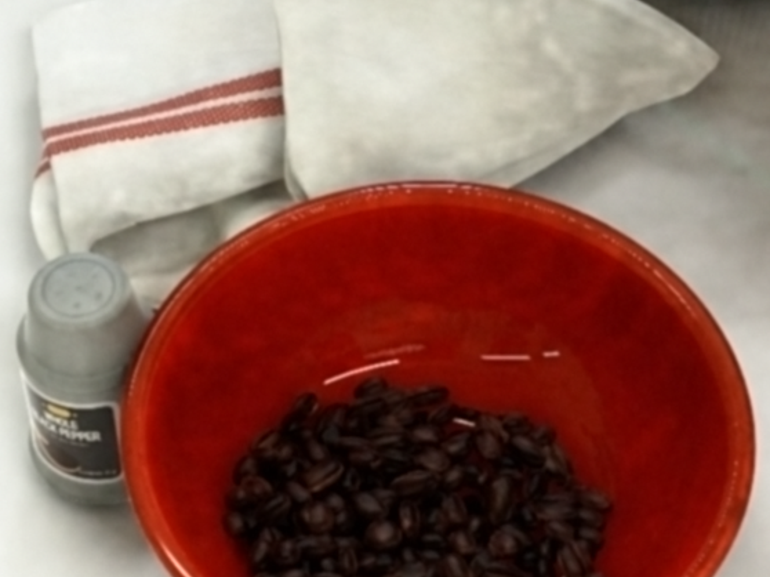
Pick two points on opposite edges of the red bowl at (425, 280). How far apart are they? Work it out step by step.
Physical size ≈ 16.2 cm
Edges: (120, 441), (756, 441)
Apparent size = 756 - 120 = 636 px
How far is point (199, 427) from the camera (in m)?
0.528
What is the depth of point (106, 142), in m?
0.571
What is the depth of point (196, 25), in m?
0.623
